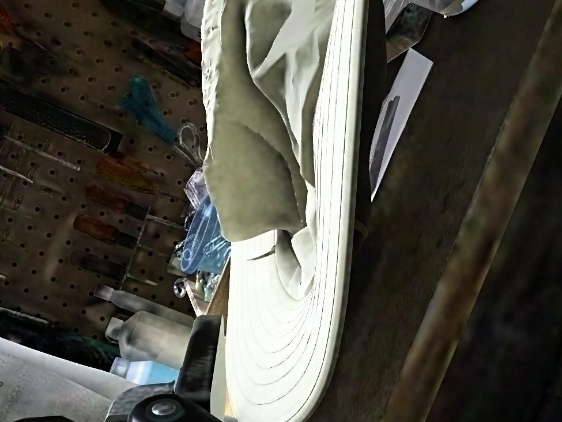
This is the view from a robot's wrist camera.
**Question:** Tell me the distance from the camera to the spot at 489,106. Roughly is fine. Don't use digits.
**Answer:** Thirty centimetres.

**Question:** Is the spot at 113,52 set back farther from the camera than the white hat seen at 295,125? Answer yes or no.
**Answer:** Yes.

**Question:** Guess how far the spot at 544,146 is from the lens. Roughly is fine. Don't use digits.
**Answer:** Twenty-nine centimetres.

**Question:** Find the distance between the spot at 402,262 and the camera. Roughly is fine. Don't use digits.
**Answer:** Thirty-two centimetres.

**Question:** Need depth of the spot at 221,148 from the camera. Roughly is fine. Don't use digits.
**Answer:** Thirty-two centimetres.

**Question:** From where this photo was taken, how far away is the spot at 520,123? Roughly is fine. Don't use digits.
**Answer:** Twenty-eight centimetres.

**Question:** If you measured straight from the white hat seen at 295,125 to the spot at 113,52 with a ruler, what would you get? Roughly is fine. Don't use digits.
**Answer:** Sixty centimetres.

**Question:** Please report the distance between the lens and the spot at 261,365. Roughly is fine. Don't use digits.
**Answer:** Thirty-six centimetres.

